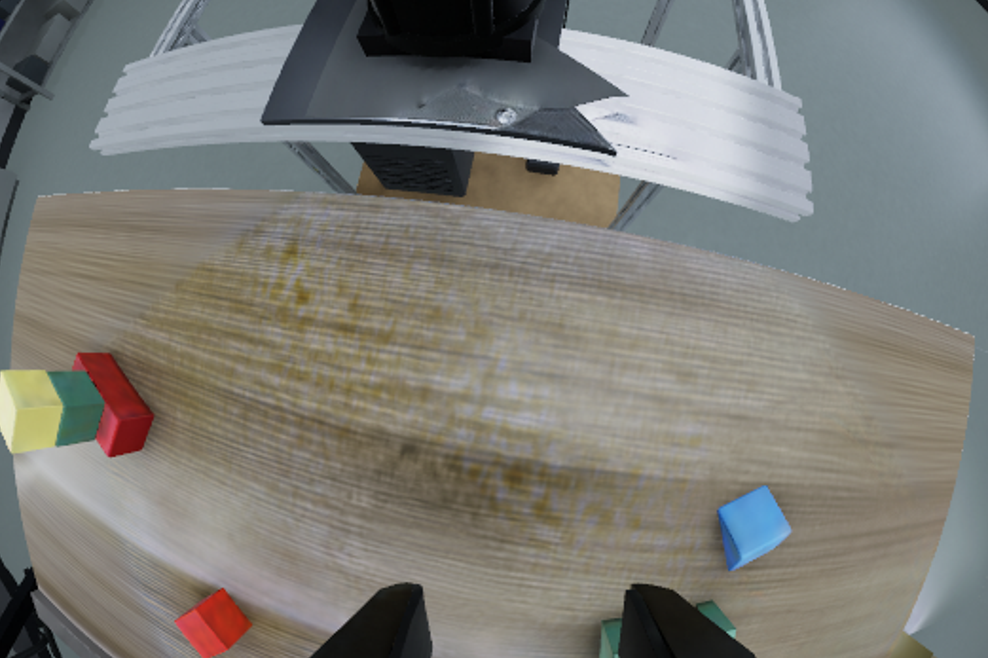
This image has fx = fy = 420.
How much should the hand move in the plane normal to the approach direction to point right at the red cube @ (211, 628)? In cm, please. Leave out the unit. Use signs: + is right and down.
(-16.5, 7.9)

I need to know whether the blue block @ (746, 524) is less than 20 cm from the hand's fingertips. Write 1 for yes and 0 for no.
1

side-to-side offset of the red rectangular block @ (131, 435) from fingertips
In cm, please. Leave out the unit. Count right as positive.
-21.8

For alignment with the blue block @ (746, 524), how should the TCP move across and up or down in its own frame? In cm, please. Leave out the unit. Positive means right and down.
(10.8, 1.1)

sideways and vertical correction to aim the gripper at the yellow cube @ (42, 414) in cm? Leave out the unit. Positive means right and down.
(-22.6, -3.9)

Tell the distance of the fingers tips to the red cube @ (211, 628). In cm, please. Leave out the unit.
19.2

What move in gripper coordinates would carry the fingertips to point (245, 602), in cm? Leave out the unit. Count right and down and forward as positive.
(-15.8, 7.5, 8.5)

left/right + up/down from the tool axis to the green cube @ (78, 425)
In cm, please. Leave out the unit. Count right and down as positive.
(-23.2, -3.0)

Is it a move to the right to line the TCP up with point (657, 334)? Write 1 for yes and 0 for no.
1

